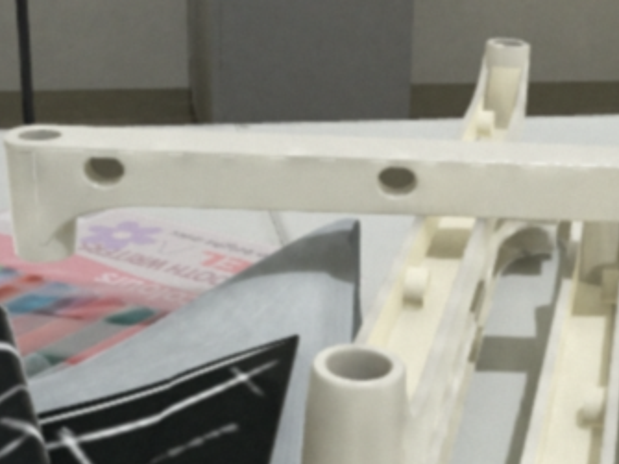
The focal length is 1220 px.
In the comparison between the spot at 477,350 and the spot at 21,407, the closer to the camera is the spot at 21,407.
The estimated depth of the spot at 549,278 from the camera is 16 inches.
Measured from the camera, the spot at 222,390 is 11 inches away.
Checking the spot at 218,350 against the spot at 104,451, the one with less depth is the spot at 104,451.
Measured point to point, the spot at 549,278 and the spot at 21,407 are 8 inches apart.
A straight line from the spot at 222,390 to the spot at 507,350 would be 4 inches long.
The depth of the spot at 507,350 is 14 inches.
The estimated distance from the spot at 218,350 to the spot at 104,451 is 2 inches.
